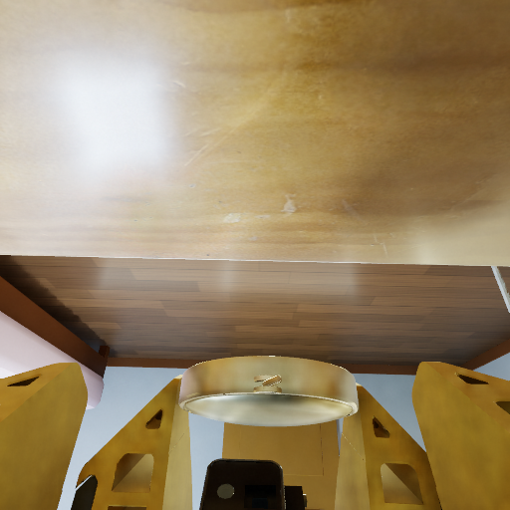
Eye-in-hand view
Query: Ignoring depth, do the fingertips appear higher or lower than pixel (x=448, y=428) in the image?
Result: Higher.
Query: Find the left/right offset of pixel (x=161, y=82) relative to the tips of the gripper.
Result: Left: 1.3 in.
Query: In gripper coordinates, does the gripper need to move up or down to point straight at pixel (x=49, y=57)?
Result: Up.
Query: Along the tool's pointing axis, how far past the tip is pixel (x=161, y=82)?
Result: Roughly 2.9 in.
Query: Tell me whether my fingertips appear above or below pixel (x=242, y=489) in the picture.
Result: Above.
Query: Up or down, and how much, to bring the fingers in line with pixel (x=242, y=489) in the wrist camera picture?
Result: Down: 4.6 in.
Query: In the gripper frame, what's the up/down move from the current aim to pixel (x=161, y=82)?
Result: Up: 2.7 in.
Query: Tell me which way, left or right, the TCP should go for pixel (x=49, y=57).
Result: Left.
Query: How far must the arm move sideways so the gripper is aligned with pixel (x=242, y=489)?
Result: Left: 0.2 in.
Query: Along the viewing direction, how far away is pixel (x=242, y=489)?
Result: Roughly 7.0 in.
